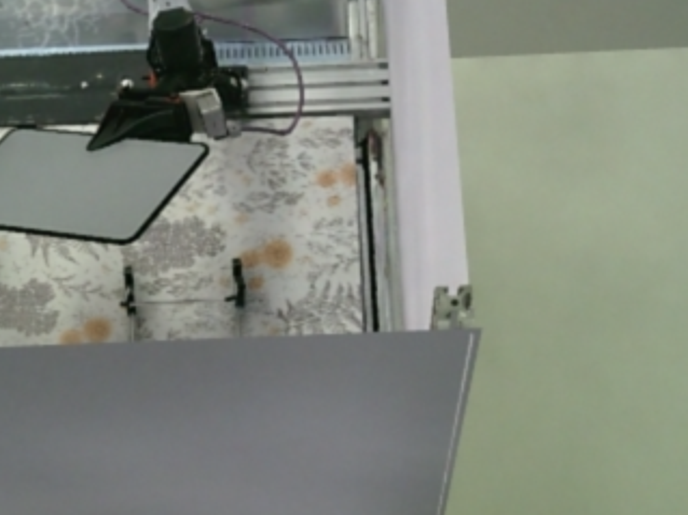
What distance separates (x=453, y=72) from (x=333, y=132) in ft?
3.211

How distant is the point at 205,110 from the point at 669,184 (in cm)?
149.9

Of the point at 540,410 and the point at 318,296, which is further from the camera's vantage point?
the point at 540,410

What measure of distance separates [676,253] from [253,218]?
44.49 inches

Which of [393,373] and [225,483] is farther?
[225,483]

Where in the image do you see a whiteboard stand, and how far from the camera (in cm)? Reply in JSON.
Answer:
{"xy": [236, 298], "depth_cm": 231.1}

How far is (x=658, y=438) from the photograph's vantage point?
119.98 inches

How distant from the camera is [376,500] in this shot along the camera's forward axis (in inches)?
68.28

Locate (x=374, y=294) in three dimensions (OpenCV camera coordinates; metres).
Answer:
(0.046, 0.056, 2.489)

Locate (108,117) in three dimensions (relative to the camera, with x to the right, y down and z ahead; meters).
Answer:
(-0.301, -0.179, 2.078)

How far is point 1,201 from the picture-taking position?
1.979 metres

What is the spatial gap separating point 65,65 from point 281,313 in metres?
0.533

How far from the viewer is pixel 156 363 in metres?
1.345

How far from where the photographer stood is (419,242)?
1.919 metres

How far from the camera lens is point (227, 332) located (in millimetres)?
2317

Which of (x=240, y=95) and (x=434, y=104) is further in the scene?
(x=240, y=95)

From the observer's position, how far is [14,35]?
252.4 centimetres

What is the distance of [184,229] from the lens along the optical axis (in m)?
2.386
